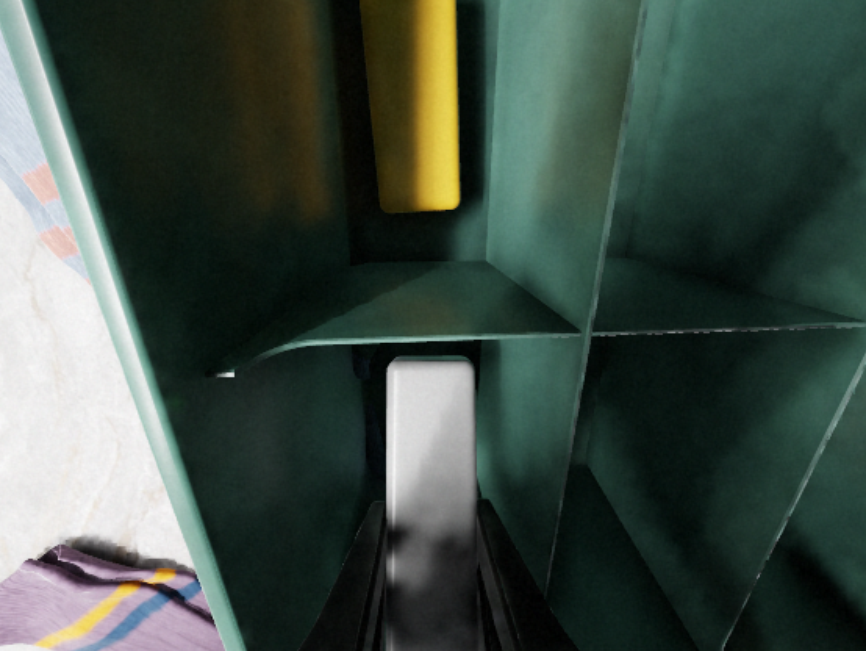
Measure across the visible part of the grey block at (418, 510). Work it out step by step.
Actual span ≈ 2.3 cm
Edges: (386, 510), (477, 510)
Span in the image = 477 - 386 = 91 px
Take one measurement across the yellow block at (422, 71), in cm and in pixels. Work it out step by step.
Actual span ≈ 2.4 cm
Edges: (367, 74), (457, 70)
Span in the image = √((457 - 367)² + (74 - 70)²) = 90 px
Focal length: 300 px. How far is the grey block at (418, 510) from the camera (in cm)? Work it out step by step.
Distance from the camera = focal length × actual span / span in the image = 300 × 2.3 / 91 = 7.6 cm
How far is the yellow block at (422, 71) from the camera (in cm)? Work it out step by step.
Distance from the camera = focal length × actual span / span in the image = 300 × 2.4 / 90 = 8.0 cm
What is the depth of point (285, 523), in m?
0.064
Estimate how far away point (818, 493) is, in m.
0.109
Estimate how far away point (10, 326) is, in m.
0.124
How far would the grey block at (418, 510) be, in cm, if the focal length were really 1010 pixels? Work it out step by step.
Distance from the camera = focal length × actual span / span in the image = 1010 × 2.3 / 91 = 25.5 cm
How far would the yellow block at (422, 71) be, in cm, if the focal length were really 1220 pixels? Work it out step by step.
Distance from the camera = focal length × actual span / span in the image = 1220 × 2.4 / 90 = 32.5 cm
